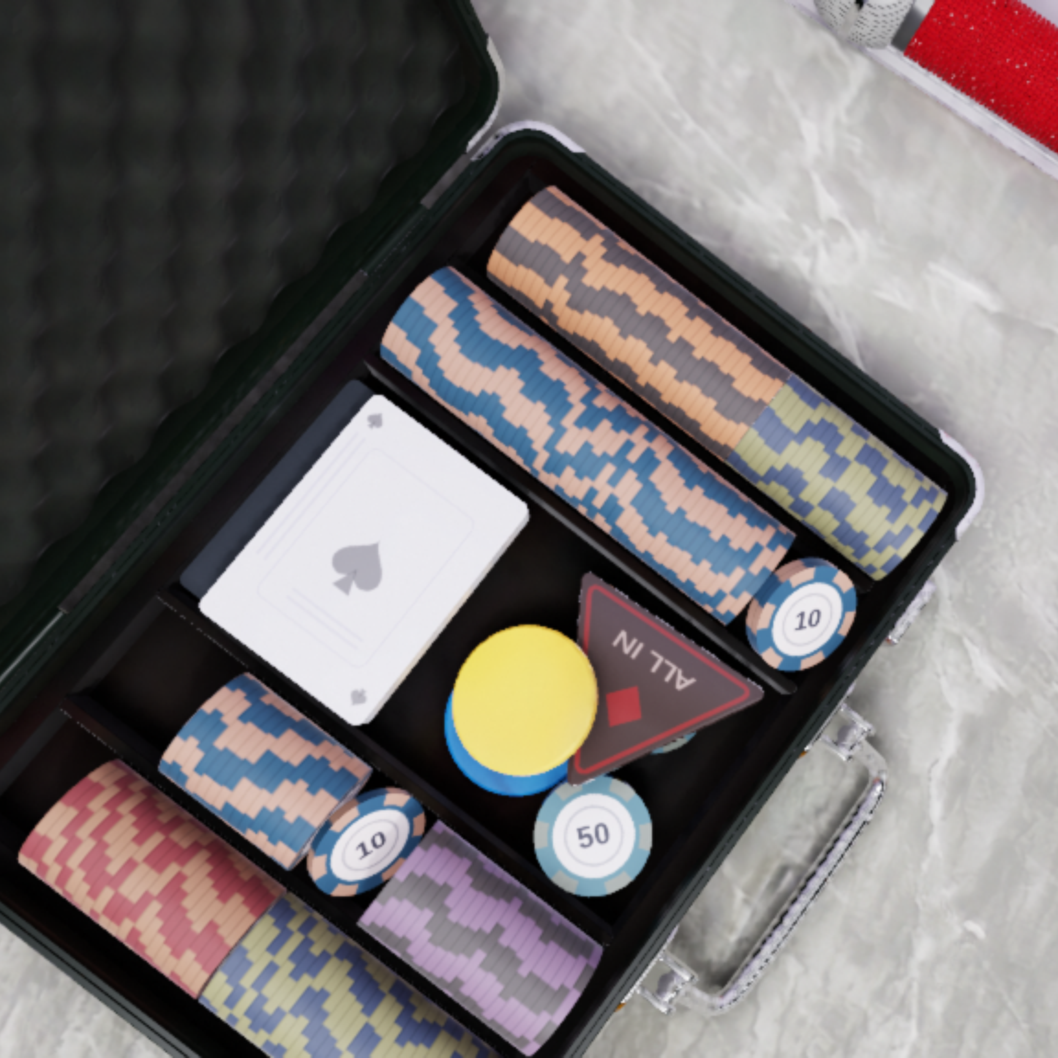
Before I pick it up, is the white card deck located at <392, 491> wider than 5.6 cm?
Yes.
